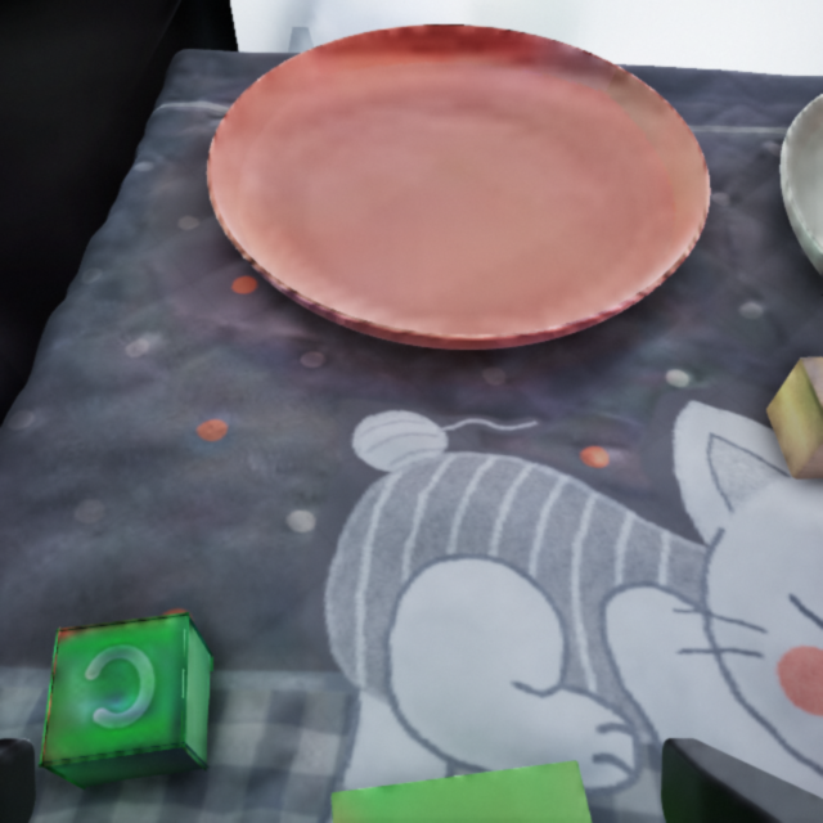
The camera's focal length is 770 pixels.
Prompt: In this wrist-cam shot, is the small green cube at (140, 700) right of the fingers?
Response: no

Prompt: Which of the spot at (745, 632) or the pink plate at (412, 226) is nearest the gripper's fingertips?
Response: the spot at (745, 632)

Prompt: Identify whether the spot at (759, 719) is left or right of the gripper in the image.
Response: right

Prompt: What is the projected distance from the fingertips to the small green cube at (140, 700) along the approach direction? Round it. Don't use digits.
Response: three inches

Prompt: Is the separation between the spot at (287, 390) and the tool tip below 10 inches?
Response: yes

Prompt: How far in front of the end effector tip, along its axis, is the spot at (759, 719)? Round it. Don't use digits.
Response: four inches

